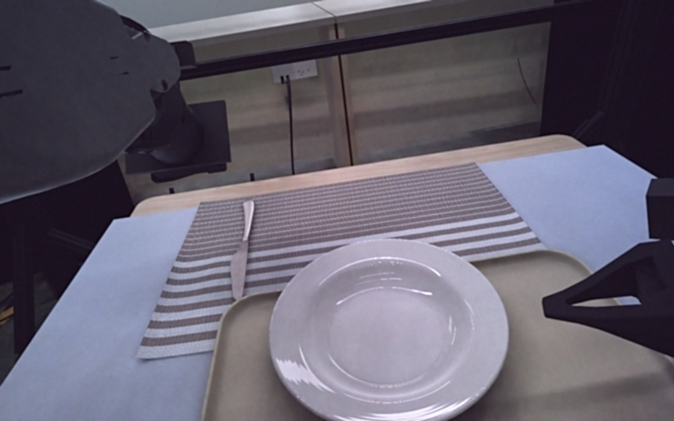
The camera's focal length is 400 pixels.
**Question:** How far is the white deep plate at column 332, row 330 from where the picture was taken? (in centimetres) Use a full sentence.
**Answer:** Along the camera's viewing axis, the white deep plate at column 332, row 330 is 38.4 centimeters out.

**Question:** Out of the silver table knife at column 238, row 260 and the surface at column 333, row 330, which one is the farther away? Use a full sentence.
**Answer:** Between the surface at column 333, row 330 and the silver table knife at column 238, row 260, the one that lies farther from the camera is the silver table knife at column 238, row 260.

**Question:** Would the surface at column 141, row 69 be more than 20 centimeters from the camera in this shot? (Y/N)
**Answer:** Y

